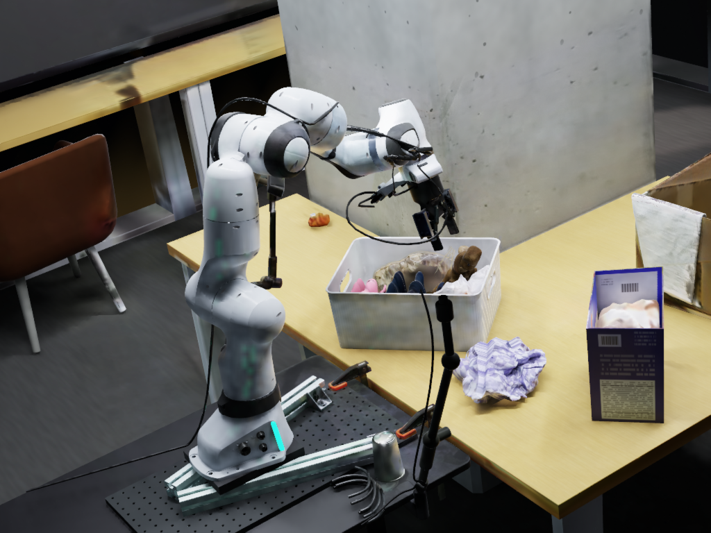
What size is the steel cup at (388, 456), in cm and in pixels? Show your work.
Physical size ≈ 10.6 cm
Edge pixels: (386, 431), (390, 482)
Size in pixels = √((390 - 386)² + (482 - 431)²) = 51 px
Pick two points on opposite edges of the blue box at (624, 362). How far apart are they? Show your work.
Physical size ≈ 34.5 cm
Edge pixels: (624, 268), (624, 421)
Size in pixels = 421 - 268 = 153 px
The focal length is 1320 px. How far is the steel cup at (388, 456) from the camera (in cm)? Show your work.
Depth = focal length × physical size / size in pixels = 1320 × 10.6 / 51 = 274.4 cm
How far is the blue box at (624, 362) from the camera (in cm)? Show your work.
Depth = focal length × physical size / size in pixels = 1320 × 34.5 / 153 = 297.6 cm
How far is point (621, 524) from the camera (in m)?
3.635
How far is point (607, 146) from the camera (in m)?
3.680
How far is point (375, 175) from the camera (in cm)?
365.2
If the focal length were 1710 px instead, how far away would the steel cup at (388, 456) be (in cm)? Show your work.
Depth = focal length × physical size / size in pixels = 1710 × 10.6 / 51 = 355.4 cm
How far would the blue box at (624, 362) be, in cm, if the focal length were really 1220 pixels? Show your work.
Depth = focal length × physical size / size in pixels = 1220 × 34.5 / 153 = 275.1 cm
